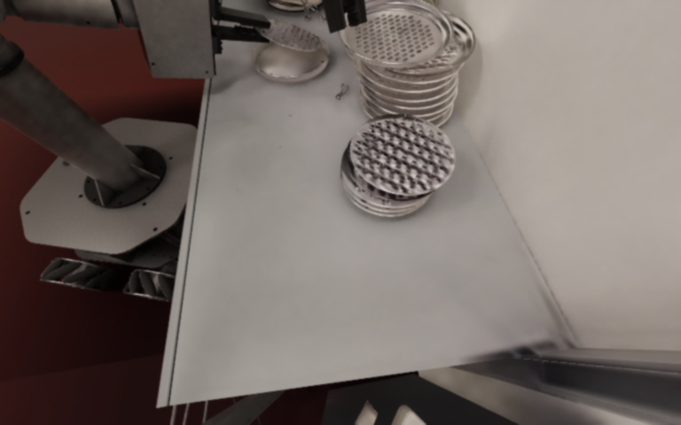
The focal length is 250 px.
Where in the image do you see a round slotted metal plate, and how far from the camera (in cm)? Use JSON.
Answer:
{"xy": [414, 10], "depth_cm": 35.8}

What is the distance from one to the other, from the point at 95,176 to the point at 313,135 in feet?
2.490

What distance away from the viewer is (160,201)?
30.95 inches

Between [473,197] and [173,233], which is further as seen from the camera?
[173,233]

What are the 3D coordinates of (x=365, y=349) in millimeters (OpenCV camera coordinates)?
(26, 139, 250)

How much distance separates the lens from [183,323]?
0.856ft

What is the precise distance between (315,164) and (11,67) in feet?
2.170

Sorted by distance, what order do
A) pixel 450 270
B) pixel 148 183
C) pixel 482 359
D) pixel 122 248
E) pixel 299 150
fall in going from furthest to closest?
pixel 148 183 > pixel 122 248 > pixel 299 150 > pixel 450 270 > pixel 482 359

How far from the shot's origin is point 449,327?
25.9cm

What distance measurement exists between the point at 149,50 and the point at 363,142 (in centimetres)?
31.4

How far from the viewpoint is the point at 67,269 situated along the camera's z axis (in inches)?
32.02

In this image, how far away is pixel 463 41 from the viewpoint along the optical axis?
0.342m

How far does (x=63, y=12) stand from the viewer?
0.870 ft

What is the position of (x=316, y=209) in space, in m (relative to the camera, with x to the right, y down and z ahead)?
(-0.032, -0.004, 0.324)

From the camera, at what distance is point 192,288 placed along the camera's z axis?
278 mm

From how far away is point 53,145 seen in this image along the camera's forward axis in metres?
0.608

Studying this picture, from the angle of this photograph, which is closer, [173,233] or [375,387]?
[375,387]

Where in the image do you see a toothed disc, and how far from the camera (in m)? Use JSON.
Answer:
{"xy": [409, 155], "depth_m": 0.279}

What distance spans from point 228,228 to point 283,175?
4.02 inches
